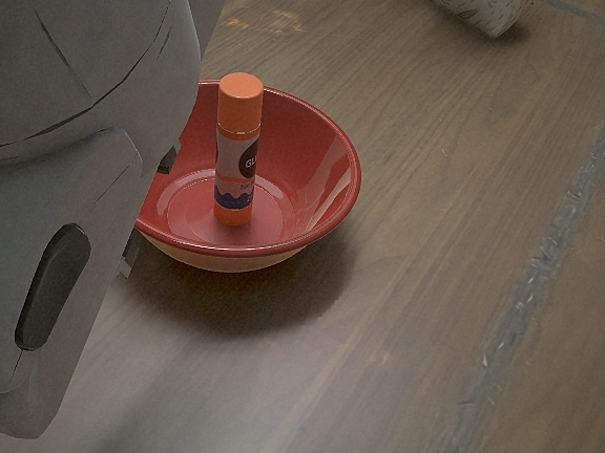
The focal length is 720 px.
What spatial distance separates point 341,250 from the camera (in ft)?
1.556

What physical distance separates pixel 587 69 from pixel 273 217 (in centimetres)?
38.0

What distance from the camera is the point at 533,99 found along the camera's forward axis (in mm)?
635

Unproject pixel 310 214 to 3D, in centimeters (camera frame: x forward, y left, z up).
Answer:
(47.7, -0.5, 0.8)

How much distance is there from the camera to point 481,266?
48.1 cm

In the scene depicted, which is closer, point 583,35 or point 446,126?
point 446,126

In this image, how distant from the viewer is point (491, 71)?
65.8 cm

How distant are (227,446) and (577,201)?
32.9 centimetres

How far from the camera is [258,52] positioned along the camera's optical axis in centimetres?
62.6

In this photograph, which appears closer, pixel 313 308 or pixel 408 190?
pixel 313 308

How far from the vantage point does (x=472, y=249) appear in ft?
1.614

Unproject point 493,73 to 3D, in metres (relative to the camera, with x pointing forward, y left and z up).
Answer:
(0.656, -0.173, 0.139)

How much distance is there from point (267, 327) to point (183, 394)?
0.065 metres

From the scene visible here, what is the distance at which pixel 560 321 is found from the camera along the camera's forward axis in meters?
0.457

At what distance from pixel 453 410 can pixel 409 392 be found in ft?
0.085

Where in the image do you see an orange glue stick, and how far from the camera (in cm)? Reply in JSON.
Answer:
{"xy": [227, 189], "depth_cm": 45.0}

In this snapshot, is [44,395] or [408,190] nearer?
[44,395]

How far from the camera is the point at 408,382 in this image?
40.9 centimetres
